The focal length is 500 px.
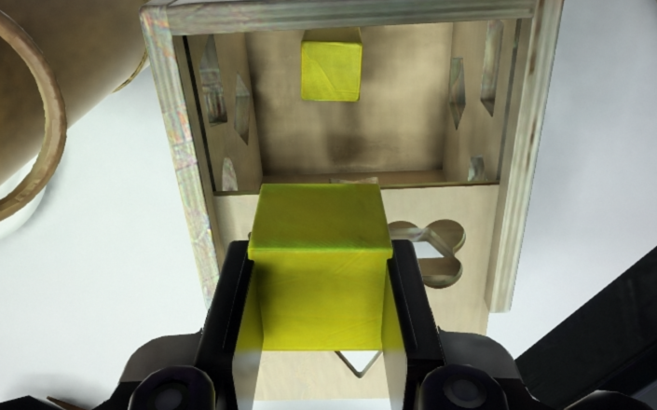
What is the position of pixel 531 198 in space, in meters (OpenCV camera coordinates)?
(0.145, -0.005, 0.360)

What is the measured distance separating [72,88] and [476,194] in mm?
165

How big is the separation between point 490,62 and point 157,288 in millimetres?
311

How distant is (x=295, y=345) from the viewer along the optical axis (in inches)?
4.51

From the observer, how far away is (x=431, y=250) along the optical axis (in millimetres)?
386

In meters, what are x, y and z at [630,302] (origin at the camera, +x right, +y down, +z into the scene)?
(0.812, 0.262, 1.366)

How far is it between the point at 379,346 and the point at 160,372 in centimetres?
5.5

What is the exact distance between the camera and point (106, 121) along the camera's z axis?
0.337 m

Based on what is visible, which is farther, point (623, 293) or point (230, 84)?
point (623, 293)

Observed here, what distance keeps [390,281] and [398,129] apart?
0.233 meters

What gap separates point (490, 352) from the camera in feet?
0.277

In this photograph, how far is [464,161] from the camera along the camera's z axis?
26.9cm

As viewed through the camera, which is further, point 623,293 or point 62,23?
point 623,293

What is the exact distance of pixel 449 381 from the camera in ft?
0.238

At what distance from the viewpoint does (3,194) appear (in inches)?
14.19

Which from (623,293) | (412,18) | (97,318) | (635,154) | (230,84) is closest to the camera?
(412,18)

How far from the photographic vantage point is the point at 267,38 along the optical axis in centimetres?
29.1
